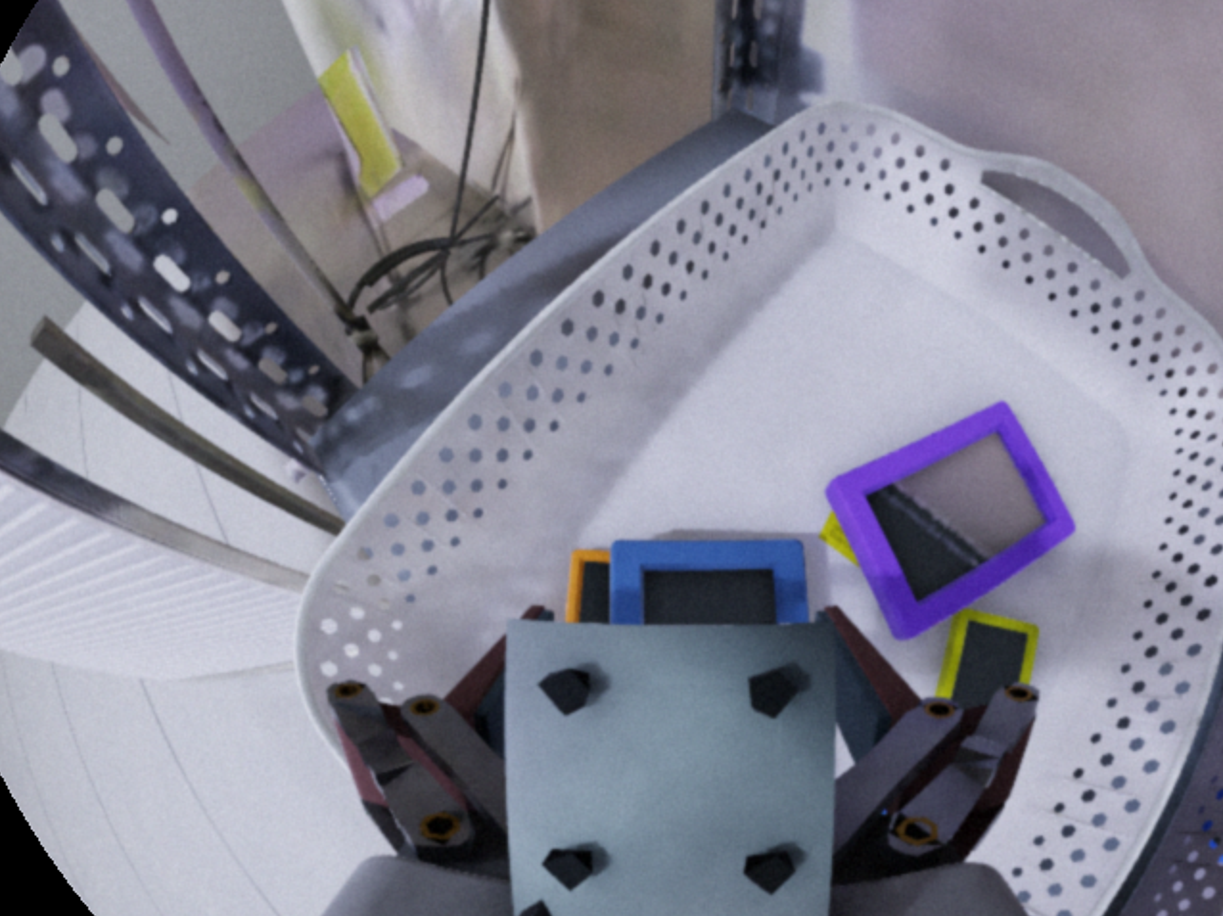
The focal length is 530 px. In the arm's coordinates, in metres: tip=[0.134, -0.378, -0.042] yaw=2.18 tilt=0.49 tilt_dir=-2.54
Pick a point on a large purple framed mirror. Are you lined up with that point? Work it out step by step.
Large purple framed mirror: at (903, 539)
Where the gripper would land: (685, 626)
Offset right in the image ≈ 0.086 m
Offset up in the image ≈ 0.030 m
Image right, in the arm's axes = (cos(yaw), sin(yaw)) = (cos(2.18), sin(2.18)) = (-0.572, 0.820)
Image up, in the arm's axes = (-sin(yaw), cos(yaw)) = (-0.820, -0.572)
Move = offset right · image right + offset up · image up = 0.086 · (-0.572, 0.820) + 0.030 · (-0.820, -0.572) = (-0.074, 0.053) m
Goal = tip + move = (0.134, -0.378) + (-0.074, 0.053) = (0.060, -0.325) m
Length of the move = √((-0.074)² + 0.053²) = 0.091 m
Lined up (within 0.02 m)? 0.091 ≥ 0.02, so no
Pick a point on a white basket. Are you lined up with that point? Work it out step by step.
White basket: at (662, 435)
Where the gripper would land: (685, 626)
Offset right in the image ≈ -0.010 m
Offset up in the image ≈ 0.080 m
Image right, in the arm's axes = (cos(yaw), sin(yaw)) = (cos(2.18), sin(2.18)) = (-0.572, 0.820)
Image up, in the arm's axes = (-sin(yaw), cos(yaw)) = (-0.820, -0.572)
Move = offset right · image right + offset up · image up = -0.010 · (-0.572, 0.820) + 0.080 · (-0.820, -0.572) = (-0.060, -0.054) m
Goal = tip + move = (0.134, -0.378) + (-0.060, -0.054) = (0.074, -0.432) m
Length of the move = √((-0.060)² + (-0.054)²) = 0.081 m
Lined up (within 0.02 m)? 0.081 ≥ 0.02, so no
